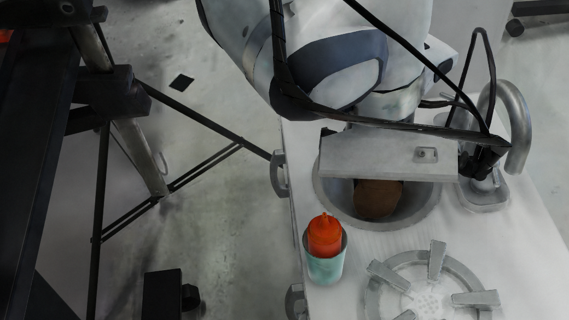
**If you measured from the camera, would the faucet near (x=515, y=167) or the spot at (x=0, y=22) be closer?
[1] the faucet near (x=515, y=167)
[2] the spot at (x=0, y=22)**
2

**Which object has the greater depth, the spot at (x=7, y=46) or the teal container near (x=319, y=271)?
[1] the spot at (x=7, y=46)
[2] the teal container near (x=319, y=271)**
2

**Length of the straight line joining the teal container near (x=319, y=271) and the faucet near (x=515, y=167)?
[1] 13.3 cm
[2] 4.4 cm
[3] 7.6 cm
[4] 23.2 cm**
4

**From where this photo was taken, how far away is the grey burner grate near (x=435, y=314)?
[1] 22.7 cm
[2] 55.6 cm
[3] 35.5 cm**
2

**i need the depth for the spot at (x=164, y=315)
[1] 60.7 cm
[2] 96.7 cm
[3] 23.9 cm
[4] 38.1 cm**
2

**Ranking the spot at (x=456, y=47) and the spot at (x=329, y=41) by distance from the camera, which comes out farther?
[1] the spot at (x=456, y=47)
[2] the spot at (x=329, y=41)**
1

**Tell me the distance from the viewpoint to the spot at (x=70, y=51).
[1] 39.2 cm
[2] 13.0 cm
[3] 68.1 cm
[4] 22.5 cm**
1

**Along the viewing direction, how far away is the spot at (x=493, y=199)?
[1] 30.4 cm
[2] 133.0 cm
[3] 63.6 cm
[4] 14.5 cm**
3

